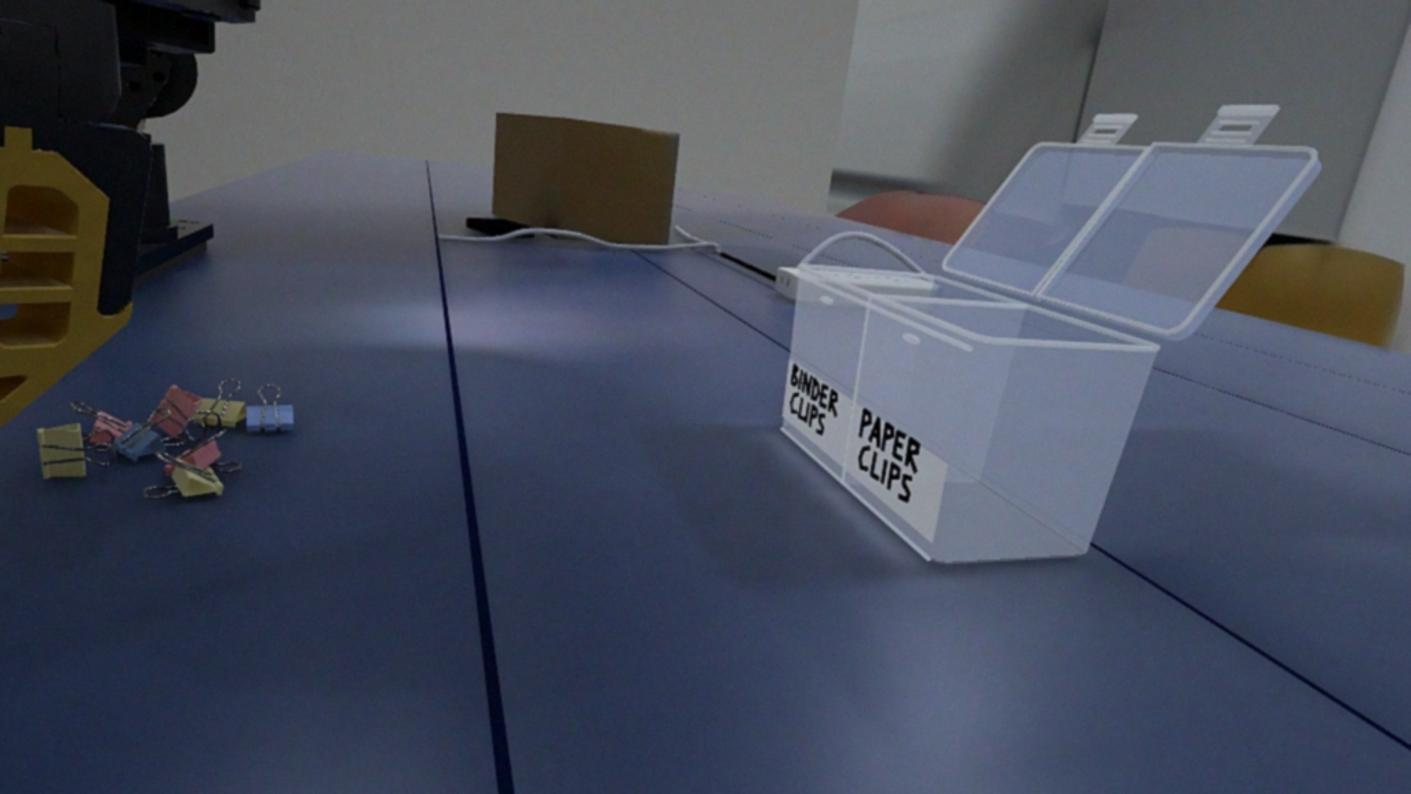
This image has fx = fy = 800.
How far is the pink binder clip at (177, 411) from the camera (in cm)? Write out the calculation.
Physical size ≈ 1.8 cm
Opposite edges: (161, 401), (206, 429)
Size in the image = √((206 − 161)² + (429 − 401)²) = 53 px
Distance from the camera = focal length × physical size / size in the image = 800 × 1.8 / 53 = 27.2 cm
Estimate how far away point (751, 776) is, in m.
0.153
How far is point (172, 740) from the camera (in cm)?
14.5
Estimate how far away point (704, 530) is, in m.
0.252
